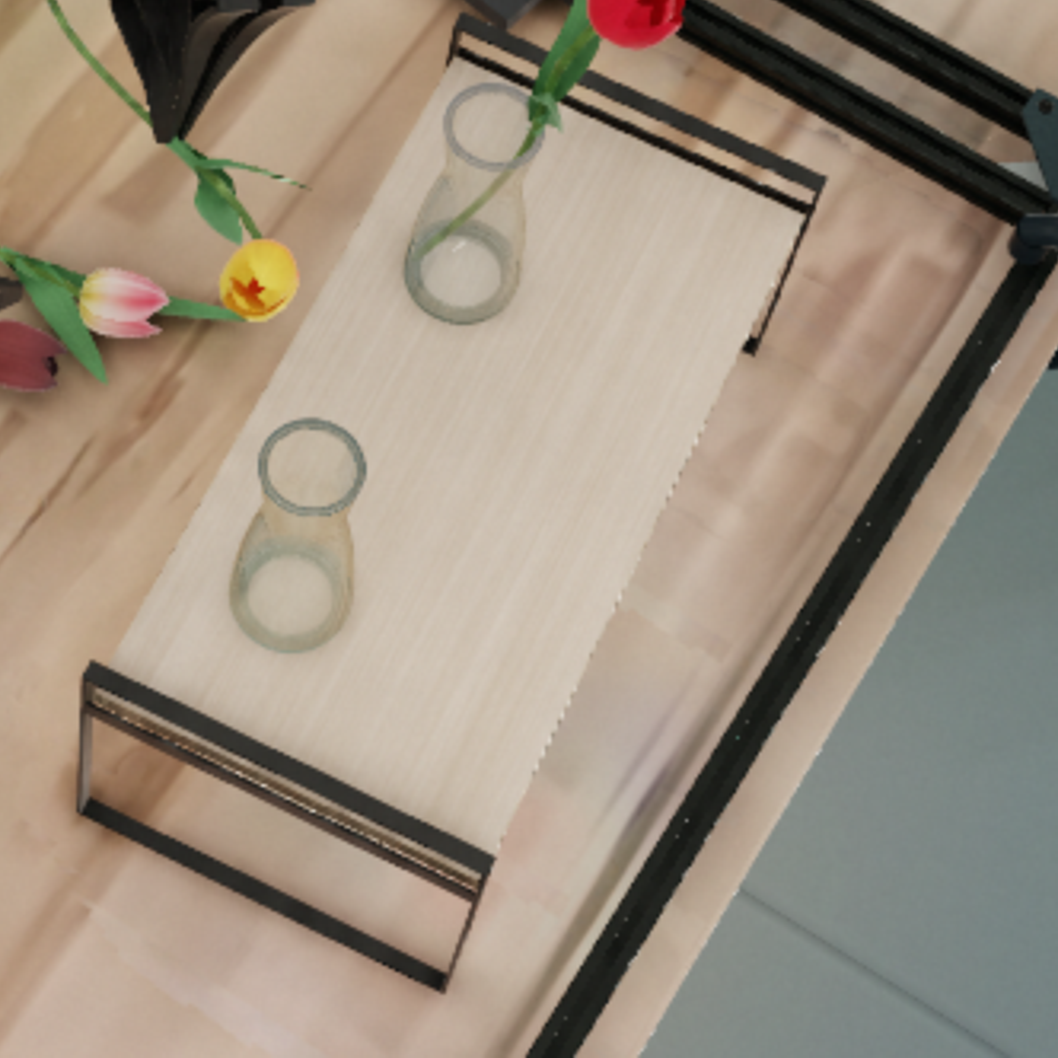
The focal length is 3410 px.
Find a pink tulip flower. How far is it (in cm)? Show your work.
Location: (106, 301)
Endpoints: (83, 362), (120, 267)
Apparent size = √((120 − 83)² + (362 − 267)²) = 102 px
Actual size ≈ 5.4 cm
Depth = focal length × actual size ÷ apparent size = 3410 × 5.4 ÷ 102 = 180.5 cm
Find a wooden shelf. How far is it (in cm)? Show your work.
Location: (565, 406)
Endpoints: (258, 402), (627, 581)
Apparent size = √((627 − 258)² + (581 − 402)²) = 410 px
Actual size ≈ 19.7 cm
Depth = focal length × actual size ÷ apparent size = 3410 × 19.7 ÷ 410 = 163.8 cm
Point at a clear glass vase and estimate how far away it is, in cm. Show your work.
Location: (294, 603)
Endpoints: (246, 530), (353, 541)
Apparent size = √((353 − 246)² + (541 − 530)²) = 108 px
Actual size ≈ 4.8 cm
Depth = focal length × actual size ÷ apparent size = 3410 × 4.8 ÷ 108 = 151.6 cm
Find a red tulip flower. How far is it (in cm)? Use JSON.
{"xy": [654, 4], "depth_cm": 143.3}
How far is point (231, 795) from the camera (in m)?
1.70
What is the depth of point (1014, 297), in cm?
186.6
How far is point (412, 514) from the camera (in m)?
1.62
